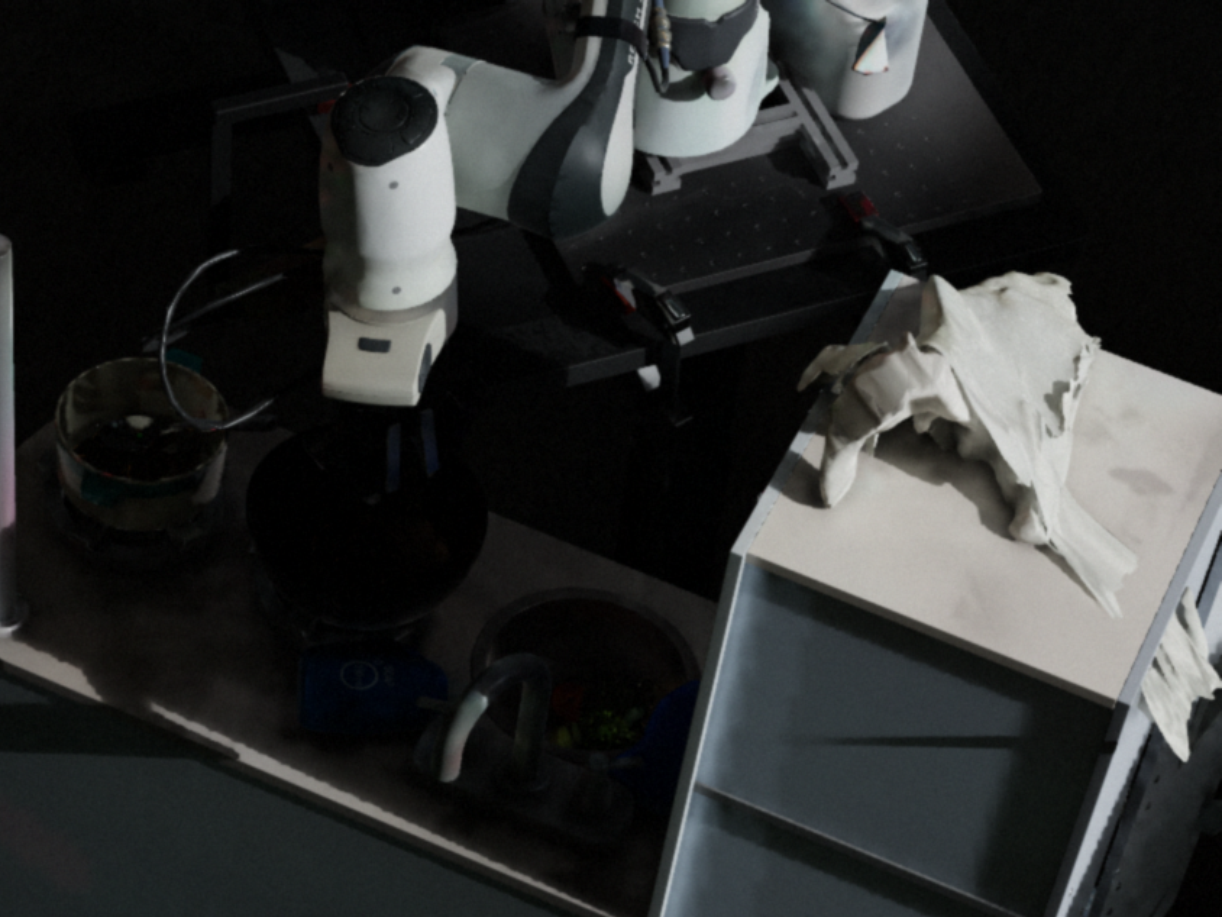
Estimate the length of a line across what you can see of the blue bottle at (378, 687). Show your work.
Real size ~ 10.5 cm
Edge pixels: (297, 687), (447, 687)
Size in the image = 447 - 297 = 150 px
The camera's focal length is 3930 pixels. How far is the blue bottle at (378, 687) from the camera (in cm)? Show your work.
Distance = focal length * real size / size in the image = 3930 * 10.5 / 150 = 275.1 cm
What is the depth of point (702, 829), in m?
2.563
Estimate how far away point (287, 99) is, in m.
3.257
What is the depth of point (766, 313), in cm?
319.6
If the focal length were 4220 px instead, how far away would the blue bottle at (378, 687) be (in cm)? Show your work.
Distance = focal length * real size / size in the image = 4220 * 10.5 / 150 = 295.4 cm
